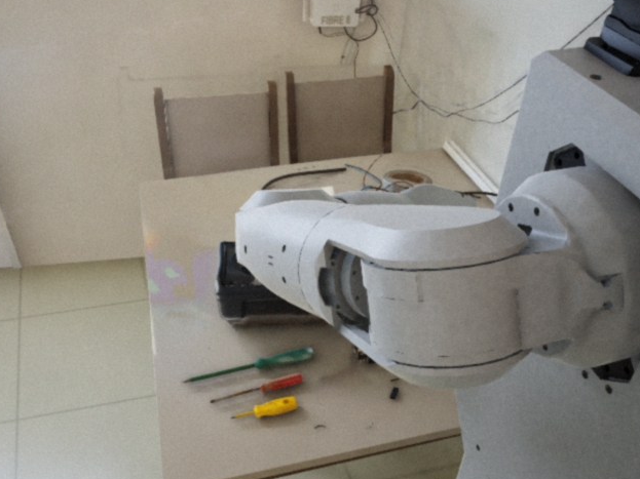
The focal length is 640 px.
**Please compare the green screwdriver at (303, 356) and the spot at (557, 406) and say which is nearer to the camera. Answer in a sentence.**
Comparing the green screwdriver at (303, 356) with the spot at (557, 406), the nearer to the camera is the spot at (557, 406).

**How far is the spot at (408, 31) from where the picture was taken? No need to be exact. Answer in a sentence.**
From where the picture was taken, the spot at (408, 31) is about 213 cm away.

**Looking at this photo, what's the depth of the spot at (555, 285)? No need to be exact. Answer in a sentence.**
The spot at (555, 285) has a depth from the camera of 43 cm.

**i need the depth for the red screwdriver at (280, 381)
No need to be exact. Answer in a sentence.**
The z-distance from the camera to the red screwdriver at (280, 381) is 113 cm.

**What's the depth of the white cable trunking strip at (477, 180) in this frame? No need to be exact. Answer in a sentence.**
From where the picture was taken, the white cable trunking strip at (477, 180) is about 166 cm away.

